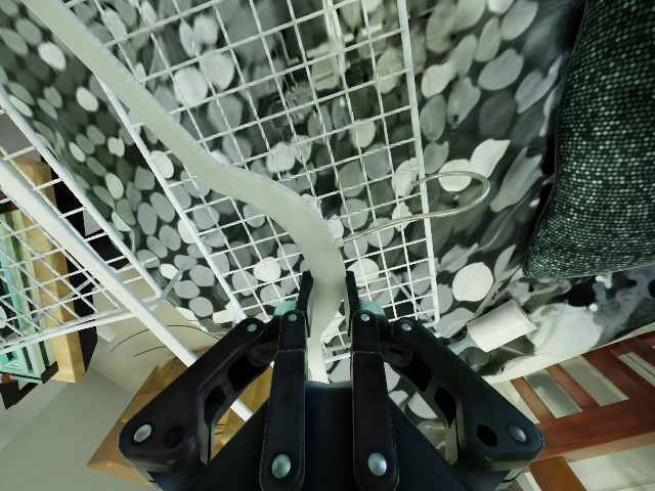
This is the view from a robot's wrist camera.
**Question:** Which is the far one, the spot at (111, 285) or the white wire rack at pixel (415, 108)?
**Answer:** white wire rack at pixel (415, 108)

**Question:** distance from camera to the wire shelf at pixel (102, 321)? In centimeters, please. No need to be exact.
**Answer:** 26

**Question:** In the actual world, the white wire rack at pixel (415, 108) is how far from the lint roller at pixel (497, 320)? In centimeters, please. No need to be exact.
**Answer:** 44

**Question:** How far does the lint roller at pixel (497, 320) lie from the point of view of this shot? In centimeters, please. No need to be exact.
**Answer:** 46

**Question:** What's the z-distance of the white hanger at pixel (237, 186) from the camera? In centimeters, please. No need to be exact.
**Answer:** 12

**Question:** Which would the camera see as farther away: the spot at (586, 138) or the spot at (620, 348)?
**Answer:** spot at (620, 348)

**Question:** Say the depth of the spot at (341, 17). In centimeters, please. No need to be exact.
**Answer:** 30

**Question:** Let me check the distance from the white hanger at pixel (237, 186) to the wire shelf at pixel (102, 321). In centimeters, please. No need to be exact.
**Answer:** 27

